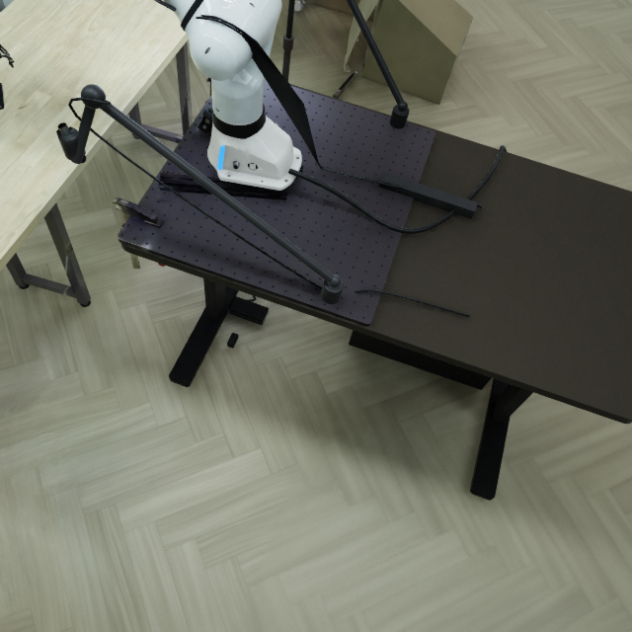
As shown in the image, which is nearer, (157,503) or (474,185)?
(474,185)

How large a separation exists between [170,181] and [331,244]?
40.3 cm

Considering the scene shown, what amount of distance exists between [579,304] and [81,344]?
1.539 metres

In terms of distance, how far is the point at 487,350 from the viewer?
1343 mm

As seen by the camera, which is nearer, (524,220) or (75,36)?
(524,220)

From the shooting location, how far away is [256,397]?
204.6 centimetres

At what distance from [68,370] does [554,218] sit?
1.542m

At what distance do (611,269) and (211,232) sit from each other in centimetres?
96.4

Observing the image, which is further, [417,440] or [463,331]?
[417,440]

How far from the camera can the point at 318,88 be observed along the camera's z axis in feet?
9.405

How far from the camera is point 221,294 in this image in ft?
6.855

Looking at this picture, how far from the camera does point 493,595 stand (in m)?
1.817

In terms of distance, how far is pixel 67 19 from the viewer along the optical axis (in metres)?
1.850

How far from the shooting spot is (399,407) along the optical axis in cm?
209.0

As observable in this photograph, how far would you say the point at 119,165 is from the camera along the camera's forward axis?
2.486 meters

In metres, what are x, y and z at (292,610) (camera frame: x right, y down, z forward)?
(-0.065, 0.827, 1.733)

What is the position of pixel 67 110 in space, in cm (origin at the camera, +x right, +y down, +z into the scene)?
(-66.7, -55.3, 165.9)
